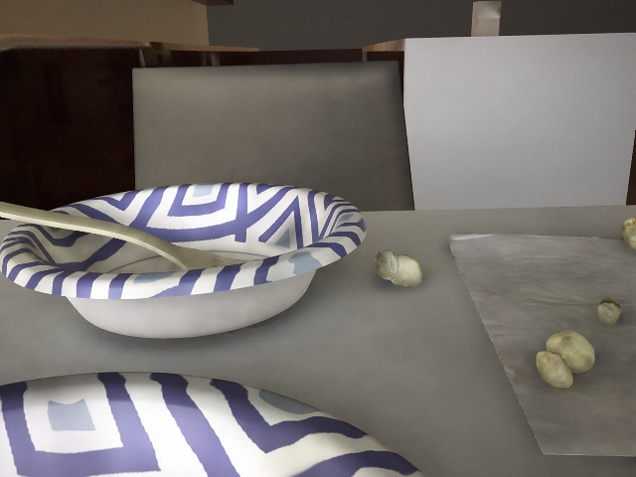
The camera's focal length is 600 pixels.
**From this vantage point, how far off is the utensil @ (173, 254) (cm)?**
About 26.7cm

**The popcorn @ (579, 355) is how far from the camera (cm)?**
About 18.5cm

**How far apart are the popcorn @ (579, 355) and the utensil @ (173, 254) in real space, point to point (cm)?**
About 16.9cm

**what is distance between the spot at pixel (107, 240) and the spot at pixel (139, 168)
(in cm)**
About 57.2cm

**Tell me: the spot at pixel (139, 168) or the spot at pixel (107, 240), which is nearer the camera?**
The spot at pixel (107, 240)

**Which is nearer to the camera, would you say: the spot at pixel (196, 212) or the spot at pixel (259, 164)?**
The spot at pixel (196, 212)

